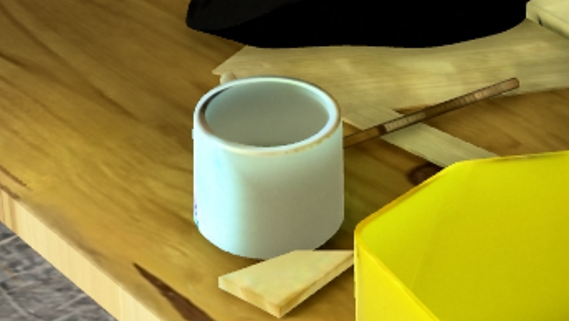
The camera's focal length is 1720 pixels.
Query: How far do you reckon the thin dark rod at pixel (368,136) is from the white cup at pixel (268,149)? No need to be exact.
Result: about 16 centimetres
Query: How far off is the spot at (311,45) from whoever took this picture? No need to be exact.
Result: about 132 centimetres
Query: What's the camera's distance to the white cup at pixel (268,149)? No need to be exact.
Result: about 106 centimetres
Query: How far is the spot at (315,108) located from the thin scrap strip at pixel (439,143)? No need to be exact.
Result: about 12 centimetres
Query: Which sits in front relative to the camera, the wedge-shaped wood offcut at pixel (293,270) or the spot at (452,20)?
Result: the wedge-shaped wood offcut at pixel (293,270)
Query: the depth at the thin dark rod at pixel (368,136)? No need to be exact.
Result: about 121 centimetres
